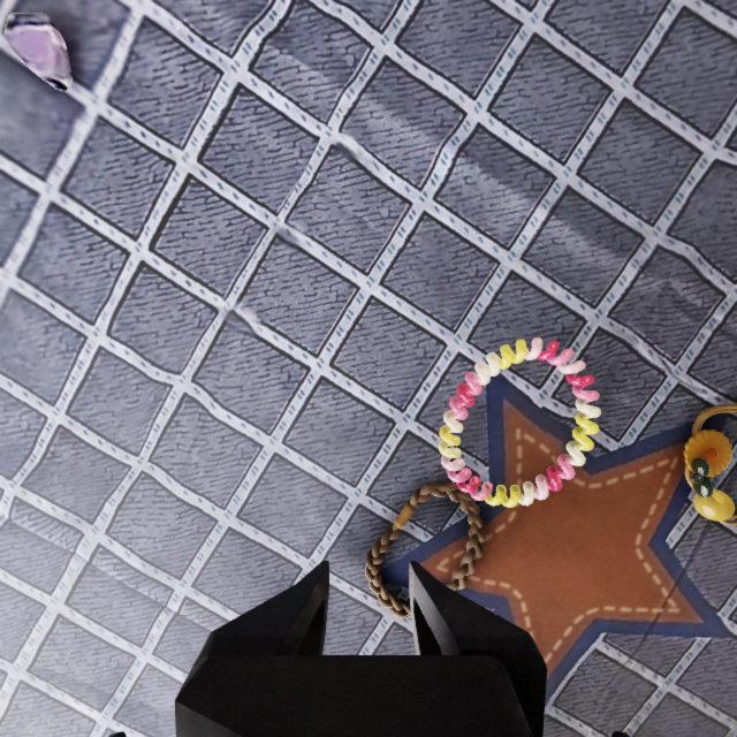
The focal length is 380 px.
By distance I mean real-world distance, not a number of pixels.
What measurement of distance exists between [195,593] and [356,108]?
0.716ft

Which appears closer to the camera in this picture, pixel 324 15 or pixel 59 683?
pixel 324 15

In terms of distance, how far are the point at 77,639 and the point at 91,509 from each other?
2.54 inches

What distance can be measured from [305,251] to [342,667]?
13.5 centimetres

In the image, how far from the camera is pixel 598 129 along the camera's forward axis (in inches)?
5.91

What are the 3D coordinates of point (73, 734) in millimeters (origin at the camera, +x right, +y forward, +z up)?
(-141, 181, -175)

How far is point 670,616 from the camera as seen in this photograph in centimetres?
17.4

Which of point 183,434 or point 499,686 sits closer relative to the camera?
point 499,686

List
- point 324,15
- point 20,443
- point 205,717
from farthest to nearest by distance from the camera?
point 20,443 → point 324,15 → point 205,717

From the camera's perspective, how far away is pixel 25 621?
6.84 inches

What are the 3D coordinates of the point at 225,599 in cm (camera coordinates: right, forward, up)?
(-6.5, 17.2, -10.5)

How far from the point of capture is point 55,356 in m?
0.16

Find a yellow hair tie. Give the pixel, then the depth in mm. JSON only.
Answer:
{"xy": [711, 462], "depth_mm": 157}

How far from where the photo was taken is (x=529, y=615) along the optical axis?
0.17 meters

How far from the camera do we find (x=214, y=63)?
146 mm

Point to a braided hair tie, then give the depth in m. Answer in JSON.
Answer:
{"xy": [457, 579], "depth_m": 0.168}

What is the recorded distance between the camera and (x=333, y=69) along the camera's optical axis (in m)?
0.14

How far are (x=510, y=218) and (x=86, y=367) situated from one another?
18.8cm

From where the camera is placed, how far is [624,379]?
0.16m
